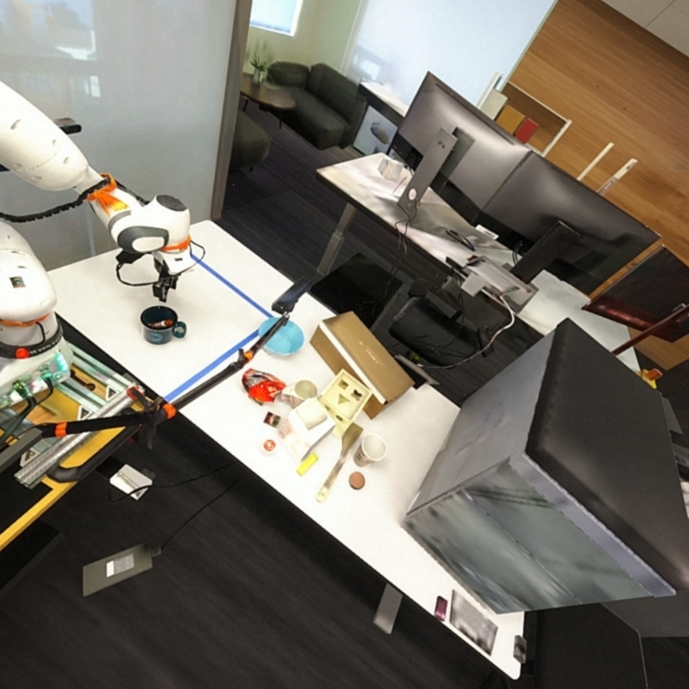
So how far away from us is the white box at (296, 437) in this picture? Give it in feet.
3.5 ft
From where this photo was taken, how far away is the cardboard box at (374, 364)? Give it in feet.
4.3 ft
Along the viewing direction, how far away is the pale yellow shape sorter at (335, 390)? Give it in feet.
3.9 ft
